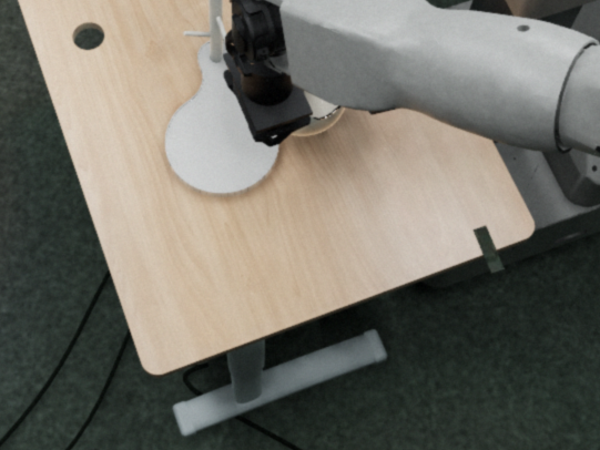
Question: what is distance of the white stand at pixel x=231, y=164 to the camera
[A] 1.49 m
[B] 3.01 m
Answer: A

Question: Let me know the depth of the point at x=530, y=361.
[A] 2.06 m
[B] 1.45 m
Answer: A

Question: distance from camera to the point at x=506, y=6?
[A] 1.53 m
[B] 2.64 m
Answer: A

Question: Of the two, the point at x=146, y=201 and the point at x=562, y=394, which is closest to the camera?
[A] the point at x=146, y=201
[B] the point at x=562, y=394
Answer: A

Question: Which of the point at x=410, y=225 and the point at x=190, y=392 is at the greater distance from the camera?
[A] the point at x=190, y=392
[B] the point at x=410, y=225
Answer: A

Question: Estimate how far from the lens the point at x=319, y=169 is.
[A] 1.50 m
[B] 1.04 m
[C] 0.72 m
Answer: A

